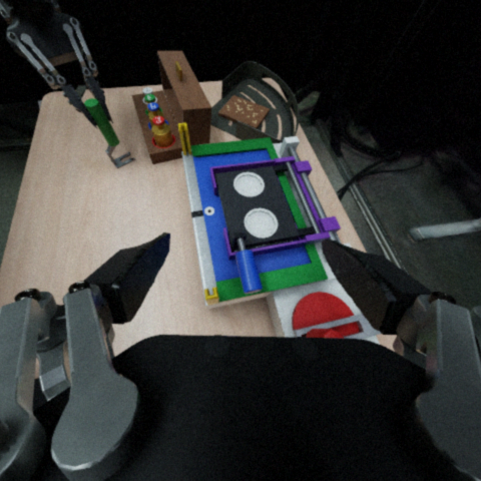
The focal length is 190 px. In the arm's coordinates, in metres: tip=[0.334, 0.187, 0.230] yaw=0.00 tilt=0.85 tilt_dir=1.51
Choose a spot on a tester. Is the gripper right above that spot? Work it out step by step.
Tester: at (270, 220)
Where the gripper would land: (231, 277)
Error right in the image: about 0.051 m
Error up in the image: about 0.080 m
Image right, in the arm's axes = (cos(yaw), sin(yaw)) = (cos(0.00), sin(0.00)) = (1.000, 0.000)
Image up, in the arm's axes = (-sin(yaw), cos(yaw)) = (0.000, 1.000)
Move = error right * image right + error up * image up = 0.051 * (1.000, 0.000) + 0.080 * (0.000, 1.000) = (0.051, 0.080) m
New position = tip + move = (0.334, 0.187) + (0.051, 0.080) = (0.385, 0.267) m
Length of the move = sqrt(0.051^2 + 0.080^2) = 0.095 m
Lined up (within 0.02 m)? 0.095 >= 0.02, so no
